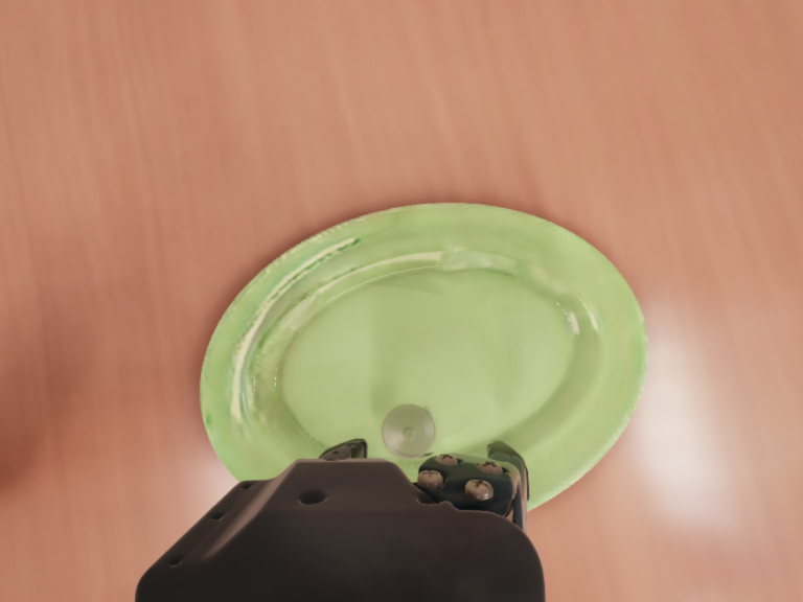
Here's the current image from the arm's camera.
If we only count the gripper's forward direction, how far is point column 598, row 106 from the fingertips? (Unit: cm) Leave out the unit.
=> 3.3
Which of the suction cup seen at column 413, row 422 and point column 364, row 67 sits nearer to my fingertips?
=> suction cup seen at column 413, row 422
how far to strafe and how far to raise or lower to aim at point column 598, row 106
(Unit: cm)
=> 12.0 to the right / 18.9 up
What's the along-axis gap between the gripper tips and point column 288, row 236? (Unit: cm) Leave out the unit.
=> 2.3
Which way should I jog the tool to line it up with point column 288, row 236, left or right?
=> left
